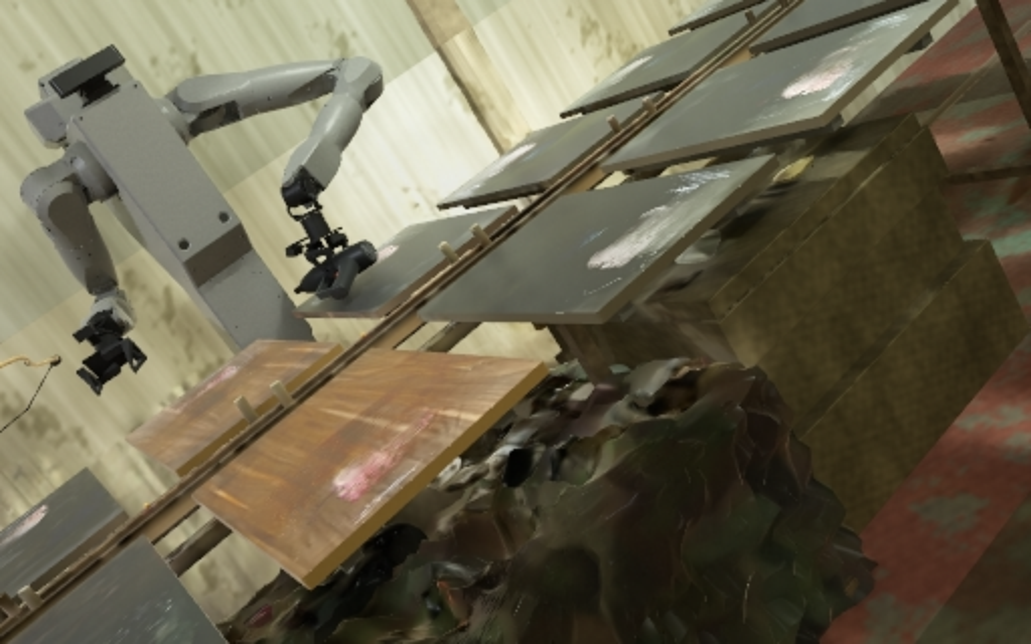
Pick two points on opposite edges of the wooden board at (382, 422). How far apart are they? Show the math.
Actual size ≈ 41.0 cm
Edge pixels: (249, 544), (457, 354)
Size in the image = √((457 − 249)² + (544 − 354)²) = 282 px
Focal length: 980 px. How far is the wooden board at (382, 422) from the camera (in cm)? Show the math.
Depth = focal length × actual size / size in the image = 980 × 41.0 / 282 = 142.5 cm
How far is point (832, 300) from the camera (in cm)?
210.6
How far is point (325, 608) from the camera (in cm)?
187.6
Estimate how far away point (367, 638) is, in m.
1.755
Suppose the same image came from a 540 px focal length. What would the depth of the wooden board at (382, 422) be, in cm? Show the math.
Depth = focal length × actual size / size in the image = 540 × 41.0 / 282 = 78.5 cm
